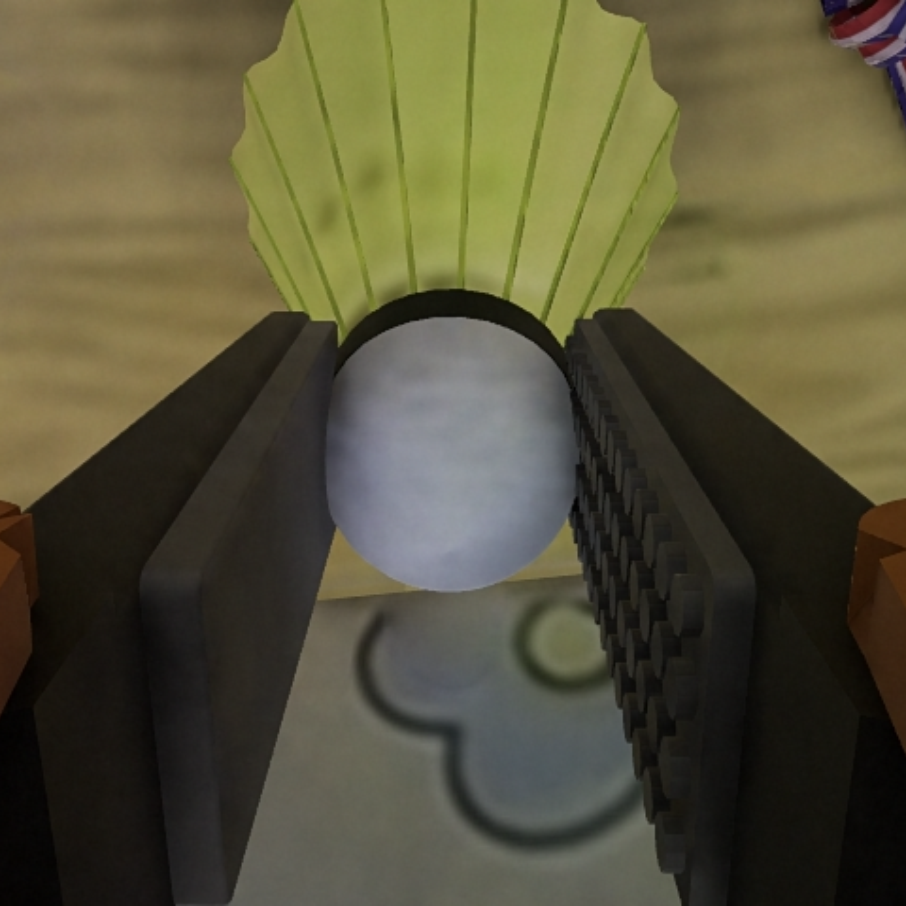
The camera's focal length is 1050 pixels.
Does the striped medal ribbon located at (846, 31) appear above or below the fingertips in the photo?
above

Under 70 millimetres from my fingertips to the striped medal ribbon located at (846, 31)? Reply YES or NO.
NO

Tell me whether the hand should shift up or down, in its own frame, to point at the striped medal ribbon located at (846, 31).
up

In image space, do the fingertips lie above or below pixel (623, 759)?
above

